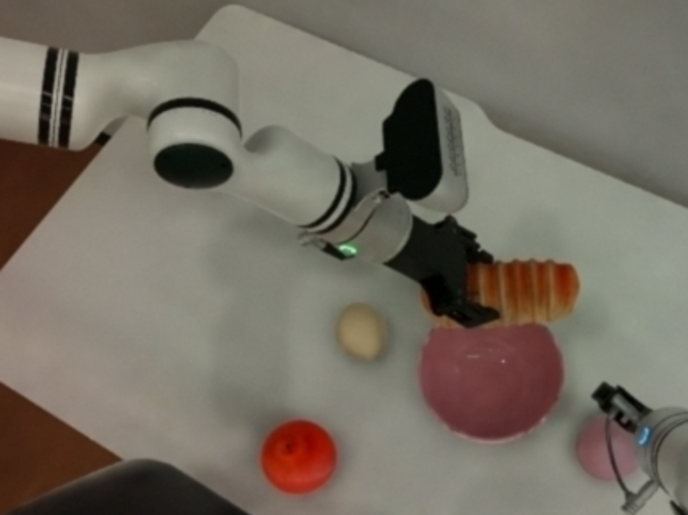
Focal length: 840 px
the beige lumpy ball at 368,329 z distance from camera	0.903 metres
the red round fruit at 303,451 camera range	0.826 metres
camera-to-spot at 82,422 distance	0.953 metres
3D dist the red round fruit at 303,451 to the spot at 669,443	0.410 metres
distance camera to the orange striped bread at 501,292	0.748 metres
